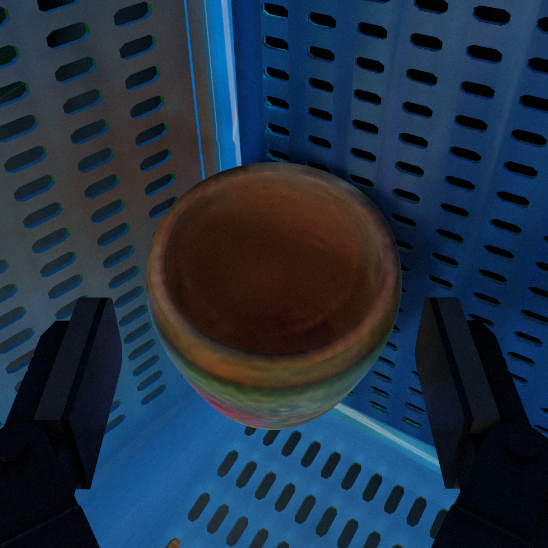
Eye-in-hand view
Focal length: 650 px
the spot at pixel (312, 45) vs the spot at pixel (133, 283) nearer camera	spot at pixel (312, 45)
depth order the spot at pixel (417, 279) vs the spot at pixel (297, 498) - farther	spot at pixel (297, 498)
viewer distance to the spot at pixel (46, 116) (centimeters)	13.8
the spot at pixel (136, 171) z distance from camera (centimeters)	16.3
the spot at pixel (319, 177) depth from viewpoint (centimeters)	15.8
